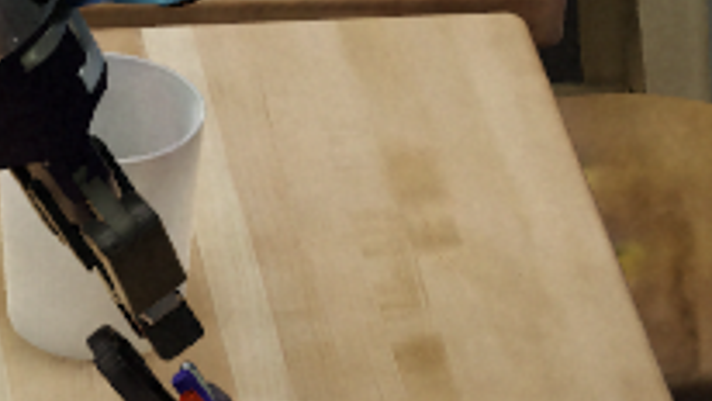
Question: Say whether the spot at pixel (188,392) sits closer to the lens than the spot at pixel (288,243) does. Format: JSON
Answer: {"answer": true}

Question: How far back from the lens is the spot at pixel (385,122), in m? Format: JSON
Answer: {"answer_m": 2.48}

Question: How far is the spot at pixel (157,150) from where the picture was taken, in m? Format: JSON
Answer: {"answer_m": 2.30}

